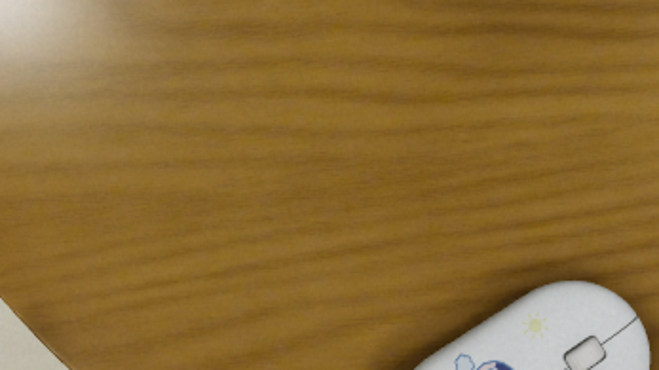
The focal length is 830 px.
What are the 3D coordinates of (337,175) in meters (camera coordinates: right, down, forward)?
(0.003, -0.004, 0.352)

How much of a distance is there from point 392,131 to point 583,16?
0.094 m

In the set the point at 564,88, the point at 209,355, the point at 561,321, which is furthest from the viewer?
the point at 209,355

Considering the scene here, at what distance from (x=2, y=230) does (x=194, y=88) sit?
104 mm

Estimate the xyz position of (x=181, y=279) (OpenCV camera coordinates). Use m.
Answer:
(-0.062, 0.040, 0.363)

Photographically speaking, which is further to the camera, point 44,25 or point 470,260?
point 44,25

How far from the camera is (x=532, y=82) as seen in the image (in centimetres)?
33.8

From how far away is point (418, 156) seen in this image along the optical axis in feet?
1.135

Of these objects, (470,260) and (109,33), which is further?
(109,33)

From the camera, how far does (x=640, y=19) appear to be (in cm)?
33.0

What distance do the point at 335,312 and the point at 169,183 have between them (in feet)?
0.295

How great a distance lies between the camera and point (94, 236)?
36.9 centimetres

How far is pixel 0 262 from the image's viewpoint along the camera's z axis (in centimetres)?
37.6

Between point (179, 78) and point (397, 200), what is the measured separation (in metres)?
0.108

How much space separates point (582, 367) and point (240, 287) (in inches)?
5.66

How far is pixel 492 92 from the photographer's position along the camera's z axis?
341 mm

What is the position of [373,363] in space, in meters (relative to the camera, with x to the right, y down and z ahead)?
(0.019, 0.074, 0.350)

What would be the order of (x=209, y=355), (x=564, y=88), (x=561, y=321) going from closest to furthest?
1. (x=561, y=321)
2. (x=564, y=88)
3. (x=209, y=355)

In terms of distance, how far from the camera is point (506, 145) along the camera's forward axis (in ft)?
1.115

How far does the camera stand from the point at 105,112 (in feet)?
1.208

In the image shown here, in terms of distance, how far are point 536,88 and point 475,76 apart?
0.026m

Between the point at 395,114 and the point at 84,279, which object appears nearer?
the point at 395,114

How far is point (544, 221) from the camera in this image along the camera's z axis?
33.8 centimetres
